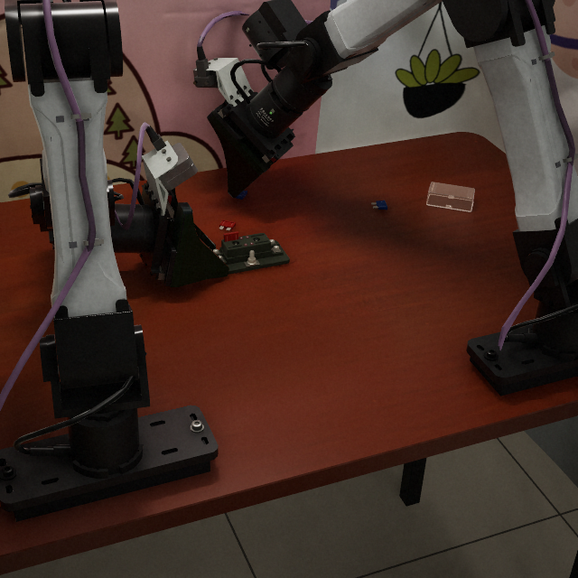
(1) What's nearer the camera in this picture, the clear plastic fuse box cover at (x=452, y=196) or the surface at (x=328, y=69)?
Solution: The surface at (x=328, y=69)
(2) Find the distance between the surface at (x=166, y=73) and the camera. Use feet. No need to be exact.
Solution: 4 ft
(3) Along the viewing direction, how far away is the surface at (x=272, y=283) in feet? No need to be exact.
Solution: 4 ft
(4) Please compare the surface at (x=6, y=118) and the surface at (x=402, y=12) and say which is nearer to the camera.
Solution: The surface at (x=402, y=12)
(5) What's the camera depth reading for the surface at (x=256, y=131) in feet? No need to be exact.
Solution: 4 ft
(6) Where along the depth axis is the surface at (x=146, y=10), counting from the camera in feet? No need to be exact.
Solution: 4 ft
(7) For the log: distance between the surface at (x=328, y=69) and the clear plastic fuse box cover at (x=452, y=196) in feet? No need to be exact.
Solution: 1 ft
